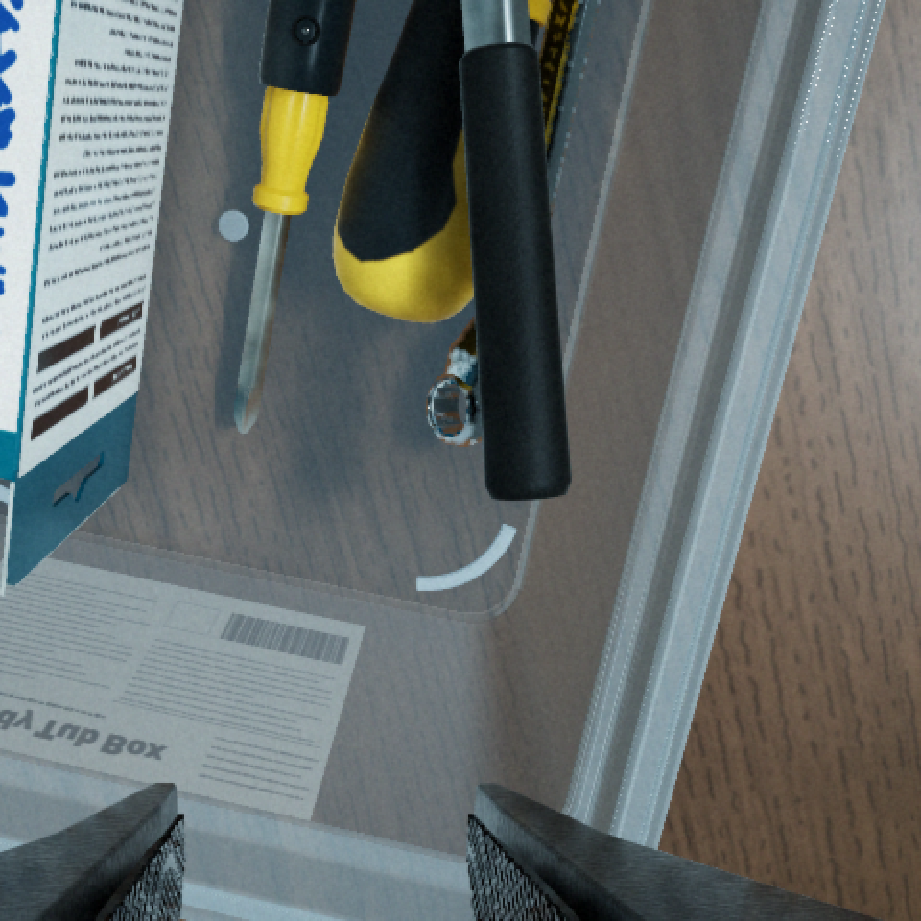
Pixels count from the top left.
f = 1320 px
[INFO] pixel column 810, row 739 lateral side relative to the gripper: right
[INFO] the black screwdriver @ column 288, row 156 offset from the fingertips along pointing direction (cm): 14
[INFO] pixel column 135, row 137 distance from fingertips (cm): 16
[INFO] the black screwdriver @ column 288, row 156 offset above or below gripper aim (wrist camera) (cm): 7 up
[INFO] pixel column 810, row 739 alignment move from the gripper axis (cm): 11 right, then 6 down
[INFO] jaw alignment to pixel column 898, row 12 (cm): 12 right, then 10 up
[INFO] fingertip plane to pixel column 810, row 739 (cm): 14
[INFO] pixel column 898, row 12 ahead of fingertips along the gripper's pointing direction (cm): 14
